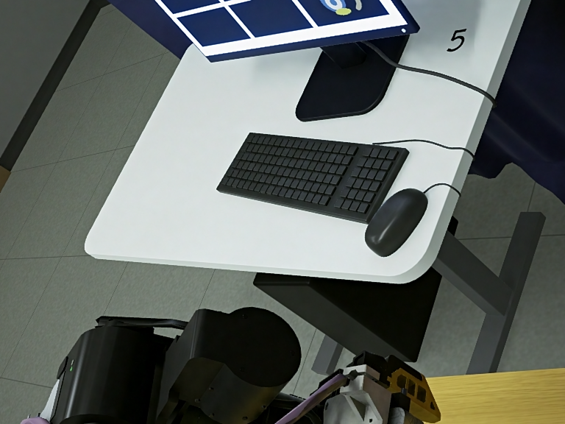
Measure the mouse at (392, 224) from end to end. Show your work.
Actual size ≈ 11.3 cm
Opposite edges: (372, 251), (418, 190)
Apparent size = √((418 − 372)² + (251 − 190)²) = 76 px
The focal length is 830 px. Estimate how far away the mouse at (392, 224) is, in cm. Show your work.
Depth = focal length × actual size ÷ apparent size = 830 × 11.3 ÷ 76 = 123.4 cm
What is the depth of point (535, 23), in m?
1.514
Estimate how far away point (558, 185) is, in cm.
208.0
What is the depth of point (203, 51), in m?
1.615
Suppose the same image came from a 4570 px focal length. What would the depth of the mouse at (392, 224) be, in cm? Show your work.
Depth = focal length × actual size ÷ apparent size = 4570 × 11.3 ÷ 76 = 679.5 cm
